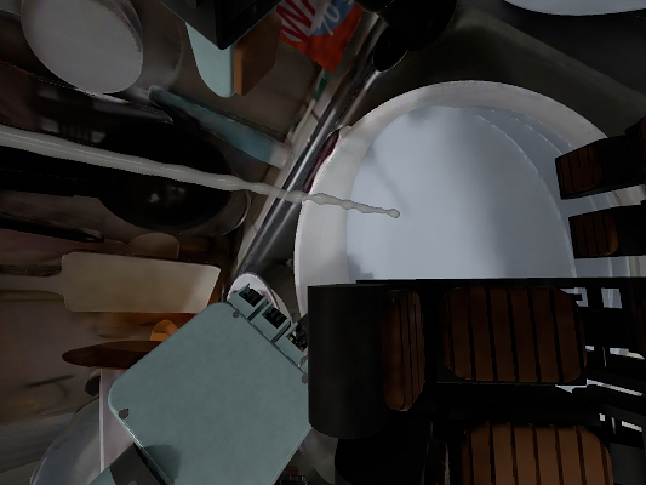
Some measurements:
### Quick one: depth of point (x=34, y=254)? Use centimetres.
35.7 cm

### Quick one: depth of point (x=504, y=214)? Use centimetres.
15.6 cm

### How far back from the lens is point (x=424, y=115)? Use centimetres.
20.0 cm

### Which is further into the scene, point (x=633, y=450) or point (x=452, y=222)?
point (x=452, y=222)

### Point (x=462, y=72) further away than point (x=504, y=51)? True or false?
true

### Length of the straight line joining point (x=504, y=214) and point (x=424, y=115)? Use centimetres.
9.0 cm

